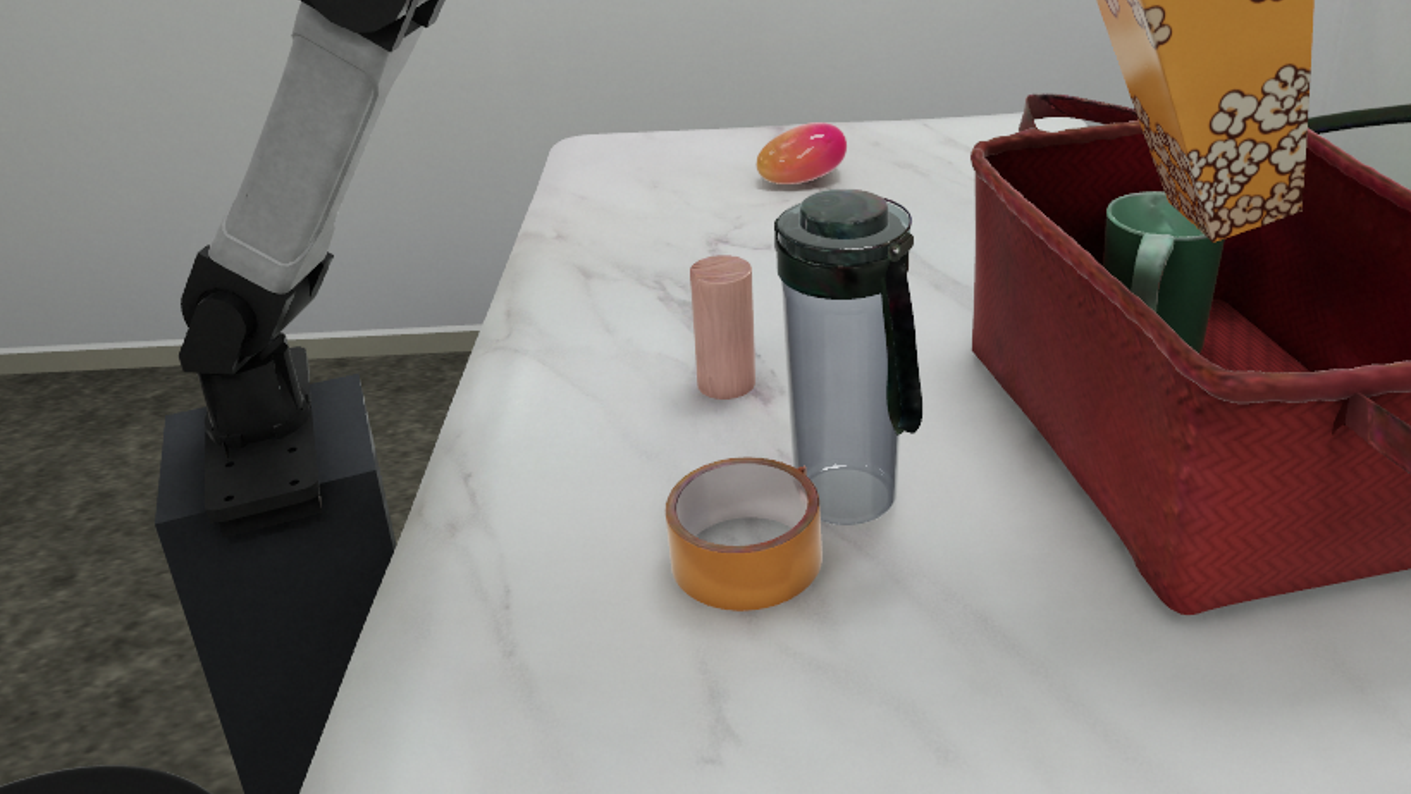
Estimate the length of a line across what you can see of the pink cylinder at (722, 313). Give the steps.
Physical size ≈ 10.9 cm
Edge pixels: (719, 255), (728, 399)
Size in pixels = √((728 - 719)² + (399 - 255)²) = 144 px
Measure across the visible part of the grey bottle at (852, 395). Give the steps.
Physical size ≈ 21.4 cm
Edge pixels: (841, 189), (859, 523)
Size in pixels = √((859 - 841)² + (523 - 189)²) = 334 px
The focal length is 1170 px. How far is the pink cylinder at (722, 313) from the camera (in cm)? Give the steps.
Depth = focal length · physical size / size in pixels = 1170 · 10.9 / 144 = 88.6 cm
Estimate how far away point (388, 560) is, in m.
0.848
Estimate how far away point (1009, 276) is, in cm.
82.7
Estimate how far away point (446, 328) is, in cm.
235.8
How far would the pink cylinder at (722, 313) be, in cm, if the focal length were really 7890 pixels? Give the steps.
Depth = focal length · physical size / size in pixels = 7890 · 10.9 / 144 = 597.2 cm
